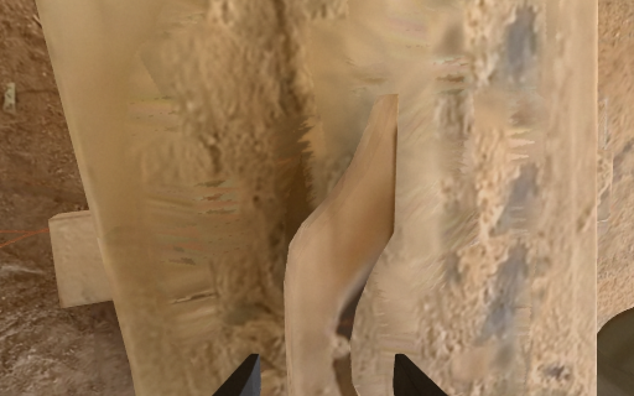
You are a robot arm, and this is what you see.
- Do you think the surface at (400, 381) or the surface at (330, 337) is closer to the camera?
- The surface at (400, 381) is nearer the lens.
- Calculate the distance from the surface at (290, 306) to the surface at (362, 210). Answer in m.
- Best guess: 0.043 meters.
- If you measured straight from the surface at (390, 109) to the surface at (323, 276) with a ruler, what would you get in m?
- Approximately 0.063 meters.
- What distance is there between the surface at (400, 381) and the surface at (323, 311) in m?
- The distance is about 0.036 meters.
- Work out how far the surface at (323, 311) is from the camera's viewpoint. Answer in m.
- About 0.156 meters.
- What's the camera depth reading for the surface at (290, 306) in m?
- Its depth is about 0.154 meters.
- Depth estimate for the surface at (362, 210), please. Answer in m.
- Maybe 0.152 meters.
